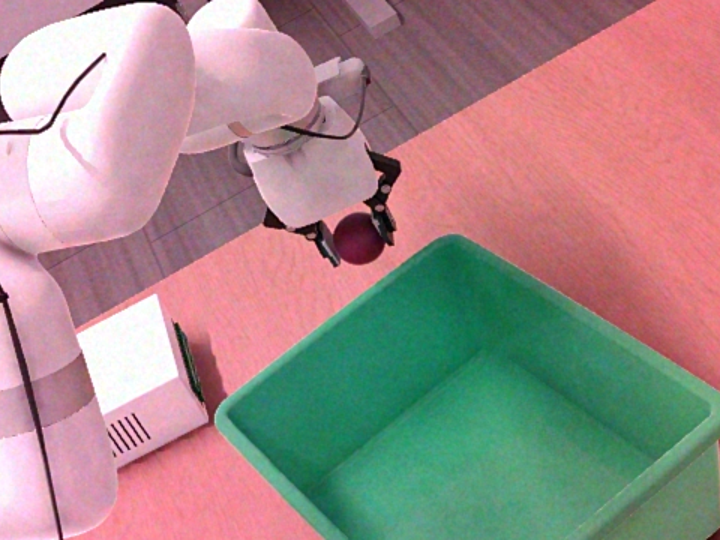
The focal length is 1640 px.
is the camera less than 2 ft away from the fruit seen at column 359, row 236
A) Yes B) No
B
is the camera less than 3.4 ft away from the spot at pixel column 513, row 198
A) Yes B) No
B
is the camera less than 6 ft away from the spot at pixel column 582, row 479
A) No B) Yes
B
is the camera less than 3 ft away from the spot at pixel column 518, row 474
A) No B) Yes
A
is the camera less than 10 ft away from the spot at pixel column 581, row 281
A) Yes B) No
A
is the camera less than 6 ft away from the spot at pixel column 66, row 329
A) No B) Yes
B
